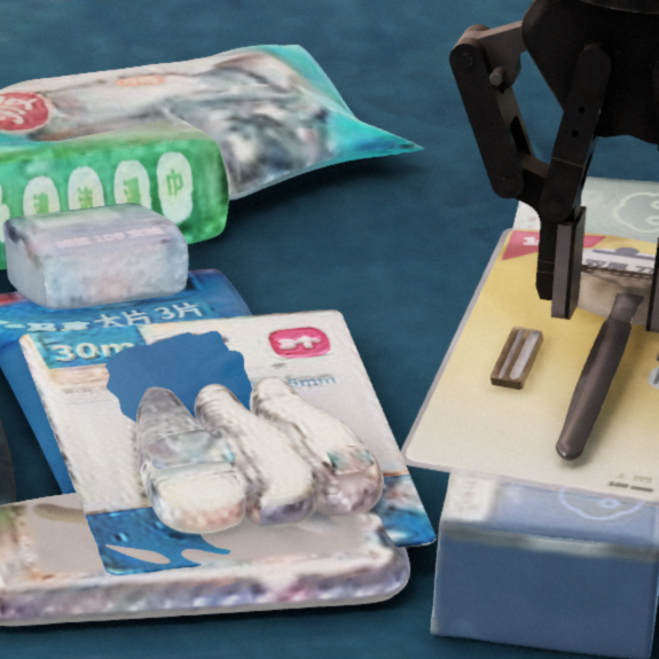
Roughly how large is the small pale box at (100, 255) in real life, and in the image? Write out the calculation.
Physical size ≈ 7.7 cm
Endpoints: (6, 267), (186, 245)
Size in pixels = sqrt((186 - 6)^2 + (267 - 245)^2) = 181 px
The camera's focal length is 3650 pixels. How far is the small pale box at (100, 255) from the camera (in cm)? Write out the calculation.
Depth = focal length * physical size / size in pixels = 3650 * 7.7 / 181 = 155.3 cm
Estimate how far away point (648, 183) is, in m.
1.477
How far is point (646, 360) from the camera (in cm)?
135.5
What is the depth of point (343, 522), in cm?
132.4
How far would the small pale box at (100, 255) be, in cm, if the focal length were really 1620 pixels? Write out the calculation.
Depth = focal length * physical size / size in pixels = 1620 * 7.7 / 181 = 68.9 cm
